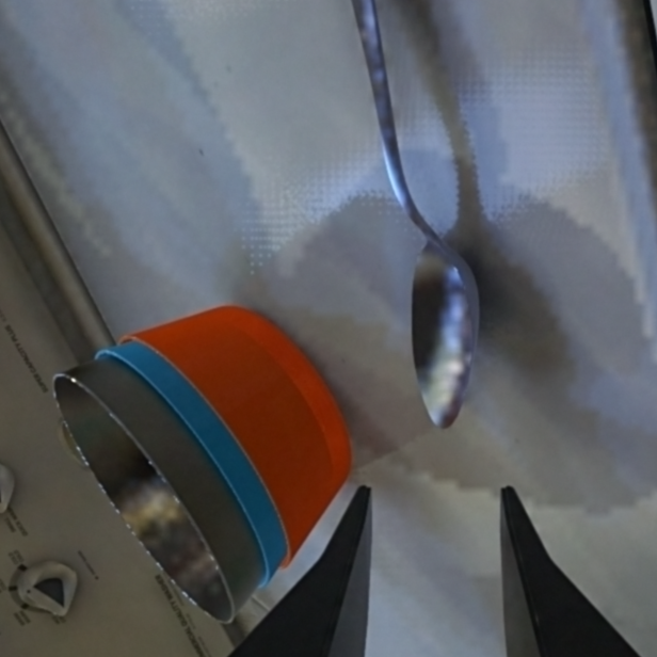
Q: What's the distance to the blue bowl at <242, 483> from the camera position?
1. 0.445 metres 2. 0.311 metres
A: 2.
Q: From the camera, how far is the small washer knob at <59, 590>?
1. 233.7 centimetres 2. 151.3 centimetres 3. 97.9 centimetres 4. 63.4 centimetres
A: 4.
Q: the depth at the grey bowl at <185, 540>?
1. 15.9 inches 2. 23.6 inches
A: 1.
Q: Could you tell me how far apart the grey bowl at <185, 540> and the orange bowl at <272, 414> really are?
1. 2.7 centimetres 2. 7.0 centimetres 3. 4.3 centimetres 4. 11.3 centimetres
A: 4.
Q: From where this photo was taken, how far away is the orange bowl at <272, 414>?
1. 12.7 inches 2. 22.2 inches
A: 1.
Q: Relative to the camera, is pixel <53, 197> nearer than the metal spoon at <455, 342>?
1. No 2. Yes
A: 1.
